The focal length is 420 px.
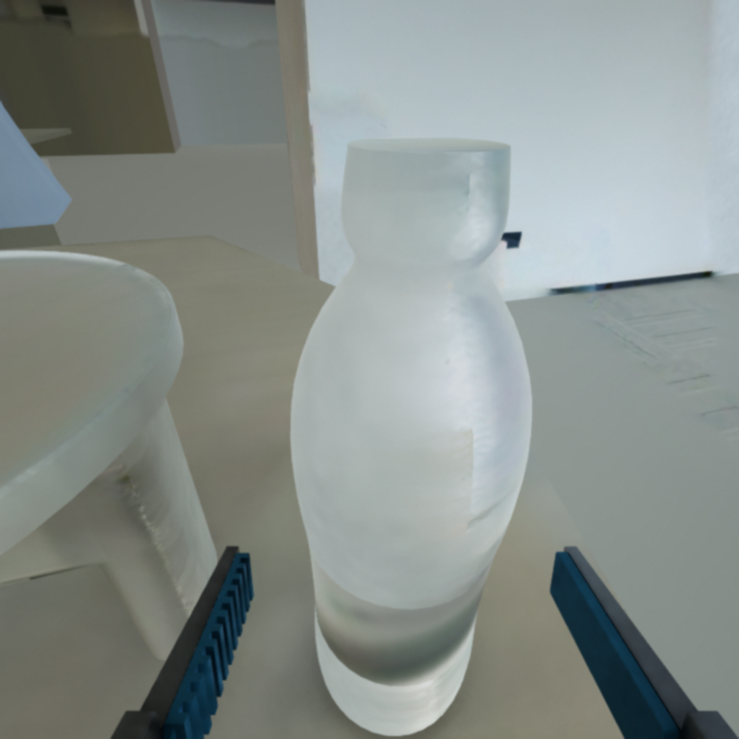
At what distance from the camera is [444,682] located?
14.2 cm

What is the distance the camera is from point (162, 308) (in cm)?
14.2

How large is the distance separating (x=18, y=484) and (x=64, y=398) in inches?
1.03

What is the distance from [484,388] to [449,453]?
0.014m

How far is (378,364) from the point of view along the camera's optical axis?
79mm

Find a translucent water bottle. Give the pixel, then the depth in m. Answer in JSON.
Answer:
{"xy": [381, 362], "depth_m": 0.079}

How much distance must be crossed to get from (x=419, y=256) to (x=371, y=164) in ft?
0.055

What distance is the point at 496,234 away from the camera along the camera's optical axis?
7.6 centimetres

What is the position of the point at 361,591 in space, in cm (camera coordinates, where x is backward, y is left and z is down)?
(-10.9, 0.2, 5.7)

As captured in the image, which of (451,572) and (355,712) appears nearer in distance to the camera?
(451,572)

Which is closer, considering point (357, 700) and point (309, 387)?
point (309, 387)

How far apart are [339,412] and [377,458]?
0.012 meters

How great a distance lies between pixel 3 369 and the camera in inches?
4.34

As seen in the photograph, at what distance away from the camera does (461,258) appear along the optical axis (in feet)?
0.243

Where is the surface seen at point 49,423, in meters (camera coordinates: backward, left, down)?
(-0.092, 0.070, 0.012)

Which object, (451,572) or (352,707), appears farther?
(352,707)

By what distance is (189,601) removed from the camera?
17.5cm

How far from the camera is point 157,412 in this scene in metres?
0.155
